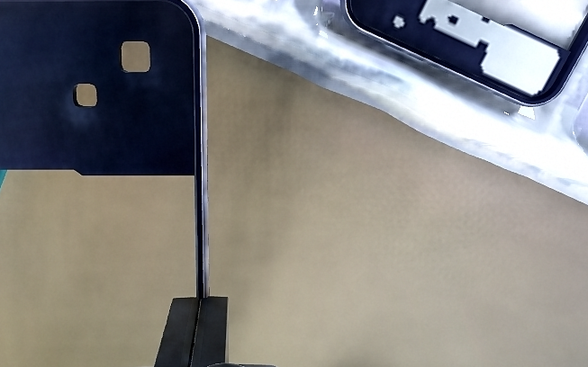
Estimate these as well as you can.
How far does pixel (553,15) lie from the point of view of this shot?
Its depth is about 8.1 inches.

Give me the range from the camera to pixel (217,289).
Roughly 10.2 inches from the viewpoint.

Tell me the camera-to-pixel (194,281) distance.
Depth: 10.2 inches.

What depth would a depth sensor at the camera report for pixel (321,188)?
9.9 inches or so.

